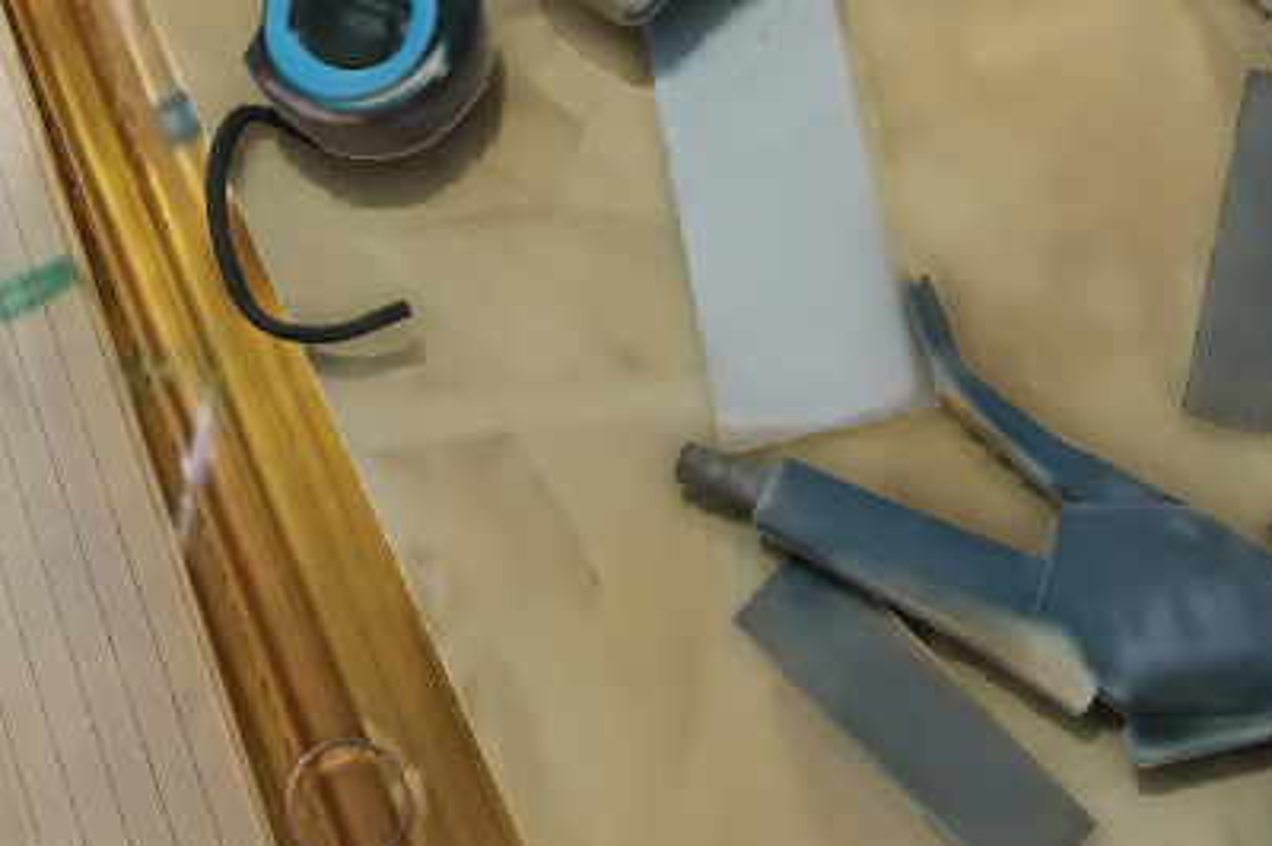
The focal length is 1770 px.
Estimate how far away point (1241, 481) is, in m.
0.464
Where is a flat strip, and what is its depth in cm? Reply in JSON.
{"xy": [802, 103], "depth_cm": 50.9}
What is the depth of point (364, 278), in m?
0.517
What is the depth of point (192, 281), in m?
1.310
